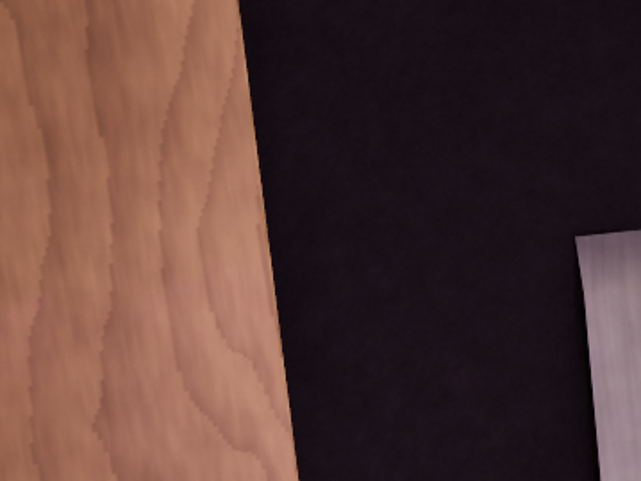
**Between the spot at [388, 101] and the spot at [11, 61], which is at greater depth?**
spot at [388, 101]

**what's the real distance the spot at [329, 179] to the spot at [131, 363]
I need it in cm.**
5.4

**Give the depth of the spot at [99, 278] relative to the camera. I need it in cm.**
21.3

**I want to know how far the spot at [329, 179] is from the camera. I need it in cm.**
25.9

**distance from camera to the spot at [131, 363], in cm?**
21.4

**Depth to the spot at [413, 106], please. I need it in cm.**
26.3

**the depth at the spot at [529, 415], in cm?**
26.8

**How far is the spot at [413, 106] located from the spot at [388, 101], in cm?**
0.4

